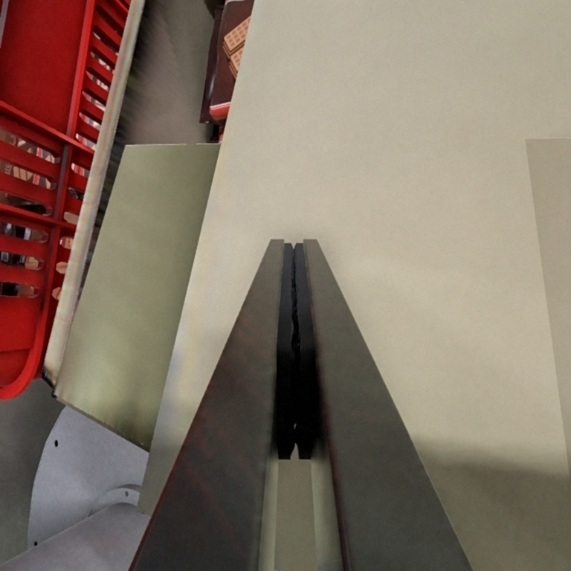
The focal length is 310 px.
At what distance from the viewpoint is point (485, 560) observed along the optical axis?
0.076 meters

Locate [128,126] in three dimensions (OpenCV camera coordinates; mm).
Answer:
(-91, -93, 183)

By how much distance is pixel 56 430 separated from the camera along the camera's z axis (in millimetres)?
511

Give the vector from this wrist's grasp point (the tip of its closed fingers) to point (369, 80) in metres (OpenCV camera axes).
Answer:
(0.025, -0.064, 0.008)

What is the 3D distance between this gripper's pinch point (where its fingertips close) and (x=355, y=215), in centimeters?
2.8

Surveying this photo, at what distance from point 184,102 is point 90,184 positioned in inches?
3.54

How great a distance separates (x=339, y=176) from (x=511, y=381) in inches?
2.92

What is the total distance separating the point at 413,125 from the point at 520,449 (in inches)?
3.64

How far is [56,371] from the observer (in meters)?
0.168

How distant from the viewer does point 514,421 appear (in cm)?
7.8

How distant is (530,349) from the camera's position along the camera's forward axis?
7.9cm

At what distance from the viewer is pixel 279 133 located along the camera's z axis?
0.110 meters

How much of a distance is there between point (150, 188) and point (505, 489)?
17.3 centimetres

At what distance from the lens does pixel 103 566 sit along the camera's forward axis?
0.321m

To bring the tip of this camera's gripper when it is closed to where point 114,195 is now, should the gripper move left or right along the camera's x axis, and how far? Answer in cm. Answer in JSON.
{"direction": "left", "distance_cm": 9.3}

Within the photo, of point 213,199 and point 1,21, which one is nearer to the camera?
point 213,199

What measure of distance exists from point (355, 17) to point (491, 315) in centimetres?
10.6

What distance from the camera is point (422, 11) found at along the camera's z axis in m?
0.099

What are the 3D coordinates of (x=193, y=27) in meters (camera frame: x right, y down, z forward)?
(-0.063, -0.176, 0.214)

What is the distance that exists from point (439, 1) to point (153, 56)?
0.167 m

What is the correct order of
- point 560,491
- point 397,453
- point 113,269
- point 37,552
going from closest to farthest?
point 397,453 → point 560,491 → point 113,269 → point 37,552

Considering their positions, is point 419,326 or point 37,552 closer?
point 419,326

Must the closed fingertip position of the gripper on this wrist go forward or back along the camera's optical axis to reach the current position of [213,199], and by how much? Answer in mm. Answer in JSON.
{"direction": "forward", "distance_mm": 23}

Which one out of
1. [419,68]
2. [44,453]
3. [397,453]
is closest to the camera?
[397,453]

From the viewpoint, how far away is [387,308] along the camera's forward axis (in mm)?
91

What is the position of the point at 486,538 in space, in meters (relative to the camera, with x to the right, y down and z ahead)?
(0.049, 0.062, 0.077)
